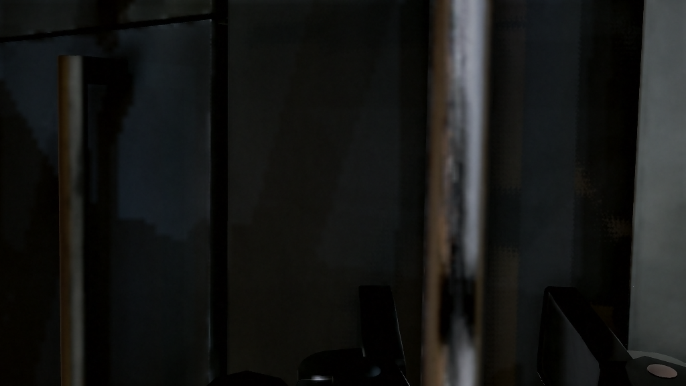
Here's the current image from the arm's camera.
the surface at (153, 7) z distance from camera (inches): 11.0
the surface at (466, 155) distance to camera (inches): 6.7
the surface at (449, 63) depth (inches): 6.7
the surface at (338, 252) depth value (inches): 9.4
